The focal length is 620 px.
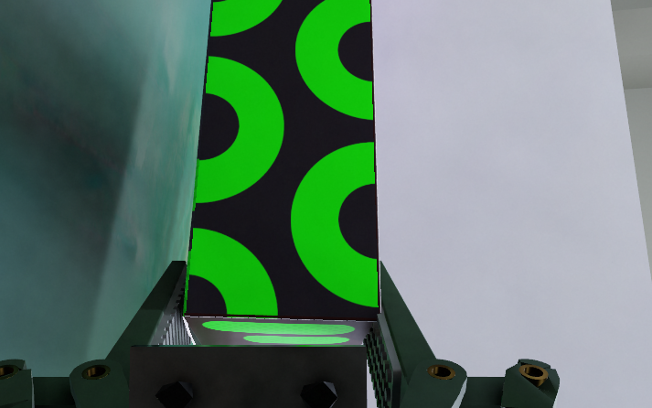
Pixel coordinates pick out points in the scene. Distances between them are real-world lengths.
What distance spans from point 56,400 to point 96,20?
0.224 metres

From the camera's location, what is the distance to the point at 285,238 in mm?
180

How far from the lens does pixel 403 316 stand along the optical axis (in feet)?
0.559

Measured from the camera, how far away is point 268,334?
7.33 inches

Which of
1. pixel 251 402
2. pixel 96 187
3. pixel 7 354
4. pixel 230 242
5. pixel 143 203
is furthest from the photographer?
pixel 143 203

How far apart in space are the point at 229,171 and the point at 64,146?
0.123m

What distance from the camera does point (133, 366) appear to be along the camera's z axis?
0.069 meters

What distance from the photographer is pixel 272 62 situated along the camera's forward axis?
20.4cm

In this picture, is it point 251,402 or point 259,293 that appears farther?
point 259,293

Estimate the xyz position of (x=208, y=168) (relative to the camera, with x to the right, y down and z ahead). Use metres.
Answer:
(-0.036, -0.011, 0.187)

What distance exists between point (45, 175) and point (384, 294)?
0.160 metres

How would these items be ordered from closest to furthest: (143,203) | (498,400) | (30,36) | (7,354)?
(498,400)
(7,354)
(30,36)
(143,203)

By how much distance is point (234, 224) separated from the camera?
0.181 metres

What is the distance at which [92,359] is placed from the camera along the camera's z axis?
0.945 feet

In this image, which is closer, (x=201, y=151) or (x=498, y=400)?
(x=498, y=400)

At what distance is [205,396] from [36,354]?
0.212m

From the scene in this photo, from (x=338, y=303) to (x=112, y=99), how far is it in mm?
197

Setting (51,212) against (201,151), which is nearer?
(201,151)

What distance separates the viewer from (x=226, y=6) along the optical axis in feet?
0.694

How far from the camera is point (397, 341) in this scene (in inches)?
6.16

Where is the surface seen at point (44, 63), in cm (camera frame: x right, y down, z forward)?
(-12.0, -6.0, 26.0)

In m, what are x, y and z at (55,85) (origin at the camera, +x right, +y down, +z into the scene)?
(-0.119, -0.052, 0.267)
